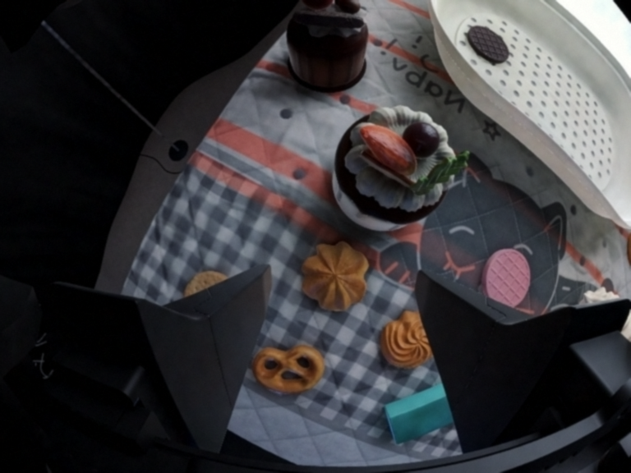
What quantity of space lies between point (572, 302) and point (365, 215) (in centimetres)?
21.8

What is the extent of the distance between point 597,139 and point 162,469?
0.386 m

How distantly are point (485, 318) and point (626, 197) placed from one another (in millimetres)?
304

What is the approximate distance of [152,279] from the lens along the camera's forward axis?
18.4 cm

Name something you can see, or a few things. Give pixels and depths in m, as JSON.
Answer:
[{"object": "cherry topped chocolate cake", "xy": [323, 48], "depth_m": 0.145}, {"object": "dark chocolate round cookie", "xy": [480, 43], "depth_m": 0.179}, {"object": "pink round cookie", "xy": [501, 268], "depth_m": 0.170}, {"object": "flower shaped brown cookie", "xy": [343, 282], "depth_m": 0.166}, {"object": "teal block", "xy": [419, 411], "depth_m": 0.155}, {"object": "brown pretzel", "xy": [290, 365], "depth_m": 0.169}]

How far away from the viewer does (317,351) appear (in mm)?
173

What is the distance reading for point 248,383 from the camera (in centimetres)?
17.7

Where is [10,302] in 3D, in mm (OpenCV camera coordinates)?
(-53, 11, 27)

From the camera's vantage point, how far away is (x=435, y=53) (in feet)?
0.624

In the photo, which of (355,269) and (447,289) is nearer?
(447,289)

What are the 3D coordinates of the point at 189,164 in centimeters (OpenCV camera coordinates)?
(-9.4, -5.3, 18.9)

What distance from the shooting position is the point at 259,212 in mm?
185

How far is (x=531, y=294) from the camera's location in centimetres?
17.5

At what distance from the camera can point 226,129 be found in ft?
0.623

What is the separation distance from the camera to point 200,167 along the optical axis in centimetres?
18.9

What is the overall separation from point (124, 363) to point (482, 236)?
0.211 metres

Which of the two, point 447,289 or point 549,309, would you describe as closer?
point 447,289

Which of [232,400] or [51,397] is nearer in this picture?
[51,397]
